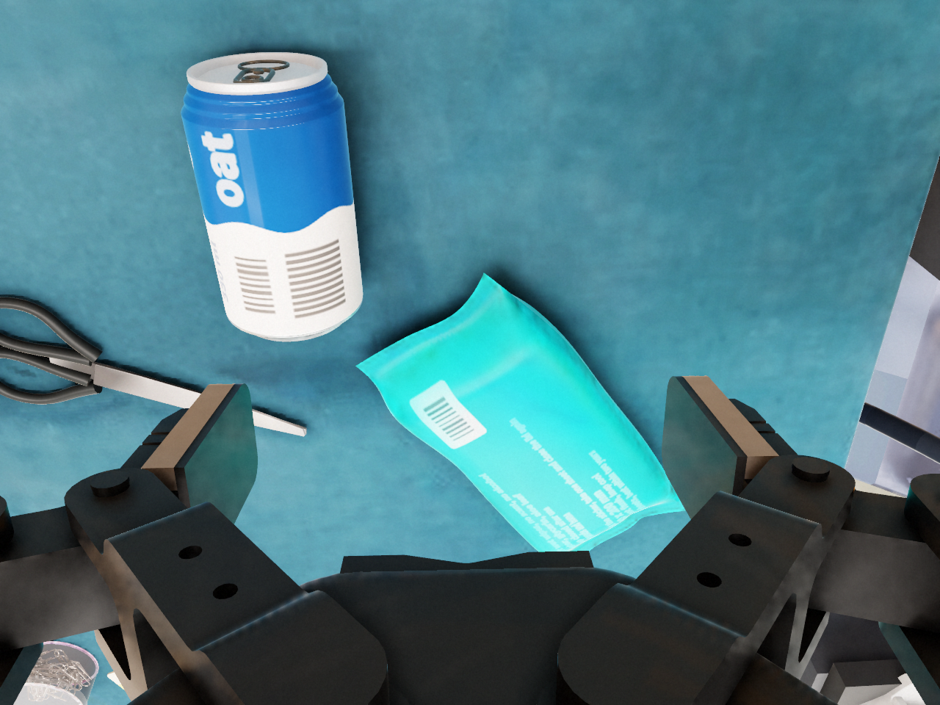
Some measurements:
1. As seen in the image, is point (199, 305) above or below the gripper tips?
above
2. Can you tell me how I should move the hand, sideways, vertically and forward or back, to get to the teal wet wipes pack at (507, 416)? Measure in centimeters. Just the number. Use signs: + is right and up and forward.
2.8, -10.0, 20.9
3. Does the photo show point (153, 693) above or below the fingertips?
below
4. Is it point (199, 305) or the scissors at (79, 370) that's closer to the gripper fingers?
point (199, 305)
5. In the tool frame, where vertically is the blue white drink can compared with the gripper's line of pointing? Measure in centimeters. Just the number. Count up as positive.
3.8
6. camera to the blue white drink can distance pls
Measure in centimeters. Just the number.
27.9
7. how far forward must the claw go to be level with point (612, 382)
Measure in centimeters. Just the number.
25.3
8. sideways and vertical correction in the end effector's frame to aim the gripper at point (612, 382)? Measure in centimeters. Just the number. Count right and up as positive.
9.4, -10.0
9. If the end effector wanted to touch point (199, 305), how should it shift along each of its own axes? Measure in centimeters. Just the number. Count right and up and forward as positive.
-13.6, -4.4, 23.3
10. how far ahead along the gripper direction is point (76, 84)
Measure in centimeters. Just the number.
20.5
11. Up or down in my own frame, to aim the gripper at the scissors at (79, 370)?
down
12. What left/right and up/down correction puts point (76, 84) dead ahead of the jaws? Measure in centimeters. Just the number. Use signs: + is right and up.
-16.7, 6.6
